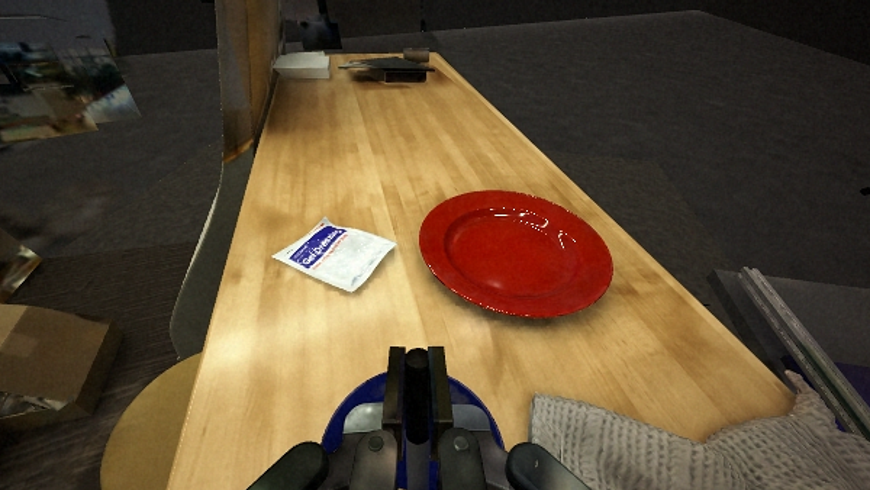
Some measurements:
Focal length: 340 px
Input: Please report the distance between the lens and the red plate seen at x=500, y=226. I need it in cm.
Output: 52.3 cm
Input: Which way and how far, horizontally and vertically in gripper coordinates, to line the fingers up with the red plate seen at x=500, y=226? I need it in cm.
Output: right 13.2 cm / down 9.2 cm
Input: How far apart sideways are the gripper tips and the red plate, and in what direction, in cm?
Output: right 13.2 cm
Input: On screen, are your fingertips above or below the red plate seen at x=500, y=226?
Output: below
